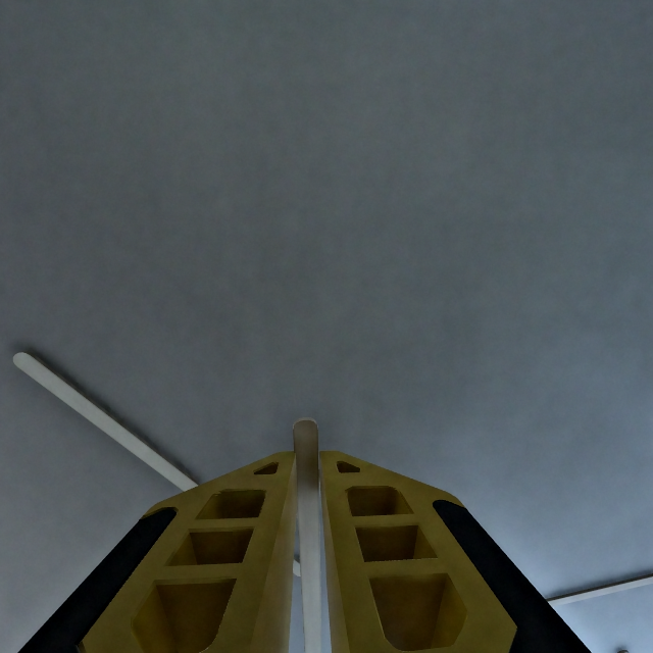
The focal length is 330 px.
How far is point (x=162, y=438) from the wooden stick at pixel (x=303, y=463)? Tell me briefly.
Answer:
That's roughly 57 mm.
I'd like the distance from the camera to the wooden stick at pixel (x=303, y=463). Tell me briefly.
Answer:
Roughly 88 mm.
Which is at a greater distance from the camera, point (x=297, y=369) or point (x=204, y=40)? Tell me briefly.
Answer:
Point (x=297, y=369) lies farther out.
Please tell me the depth of point (x=263, y=389) as seen from the camera. Tell me briefly.
Answer:
About 107 mm.
